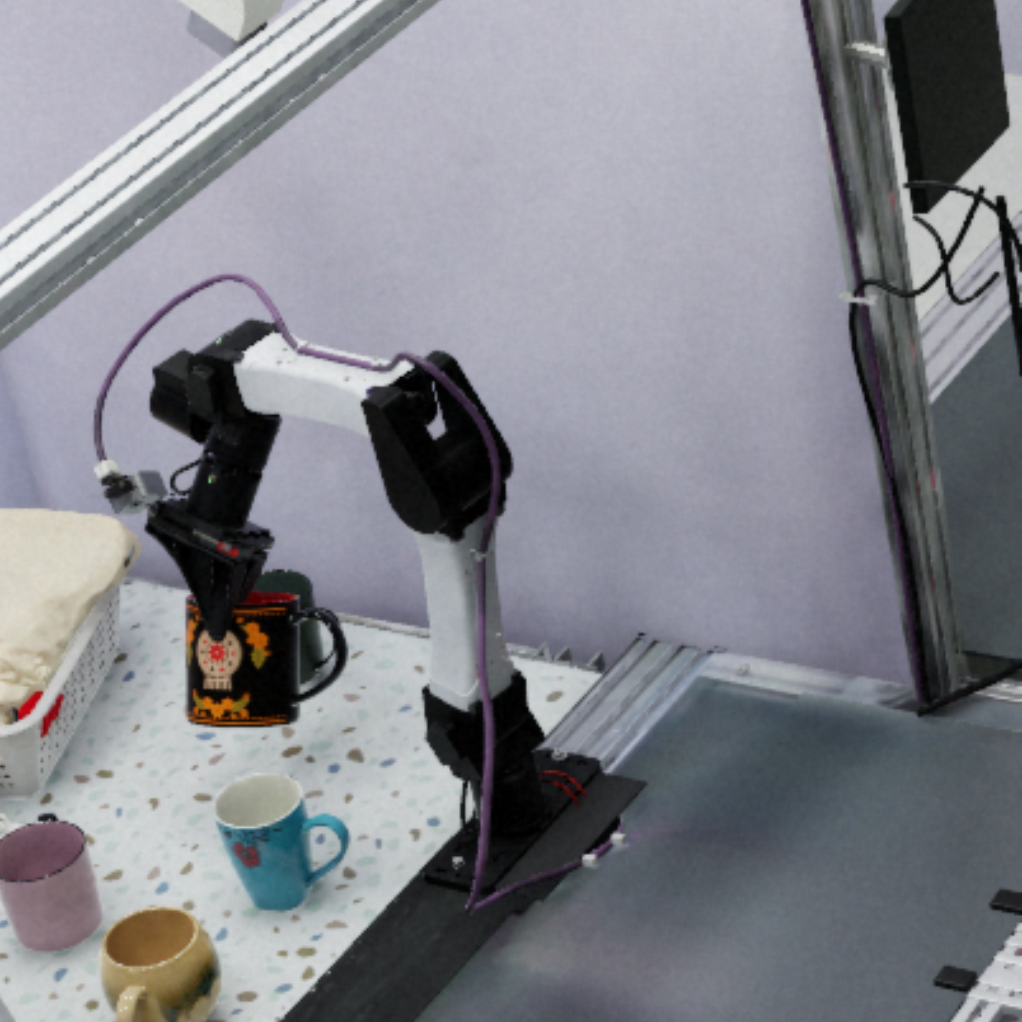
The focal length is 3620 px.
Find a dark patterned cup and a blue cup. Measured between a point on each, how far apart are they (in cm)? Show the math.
Dark patterned cup: pixel (245, 662), depth ≈ 322.2 cm
Blue cup: pixel (263, 860), depth ≈ 314.7 cm
Offset across the image ≈ 17.1 cm
Depth offset = 322.2 - 314.7 = 7.5 cm
Straight-line distance = √(offset across the image² + depth offset²) = √(17.1² + 7.5²) = 18.7 cm
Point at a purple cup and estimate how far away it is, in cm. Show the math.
Position in the image: (49, 885)
Edge pixels: (27, 824), (68, 947)
Span in the image = √((68 - 27)² + (947 - 824)²) = 130 px
Actual span ≈ 11.9 cm
Depth = focal length × actual span / span in the image = 3620 × 11.9 / 130 = 331.4 cm
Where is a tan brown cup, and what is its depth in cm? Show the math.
Position in the image: (158, 944)
Edge pixels: (102, 986), (220, 959)
Span in the image = √((220 - 102)² + (986 - 959)²) = 121 px
Actual span ≈ 10.2 cm
Depth = focal length × actual span / span in the image = 3620 × 10.2 / 121 = 305.2 cm
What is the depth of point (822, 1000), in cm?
292.6
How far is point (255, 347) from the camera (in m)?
3.12
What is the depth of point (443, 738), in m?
3.15
